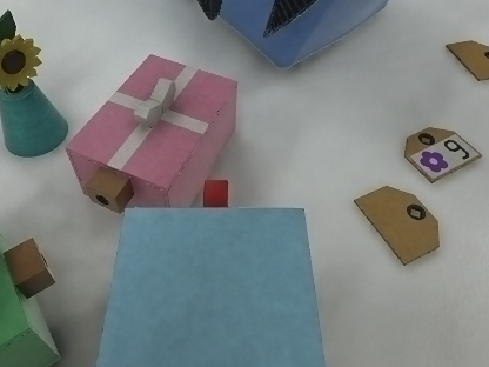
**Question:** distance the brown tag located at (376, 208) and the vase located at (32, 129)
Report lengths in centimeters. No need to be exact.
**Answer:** 26 cm.

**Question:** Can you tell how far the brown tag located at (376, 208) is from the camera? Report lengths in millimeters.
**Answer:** 305 mm.

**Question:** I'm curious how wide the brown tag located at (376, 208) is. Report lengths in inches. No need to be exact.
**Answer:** 2 in.

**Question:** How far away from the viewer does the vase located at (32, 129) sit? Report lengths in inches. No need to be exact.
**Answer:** 13 in.

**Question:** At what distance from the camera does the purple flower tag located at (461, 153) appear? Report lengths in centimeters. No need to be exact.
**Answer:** 34 cm.

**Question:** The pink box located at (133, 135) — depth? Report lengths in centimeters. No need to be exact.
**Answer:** 28 cm.

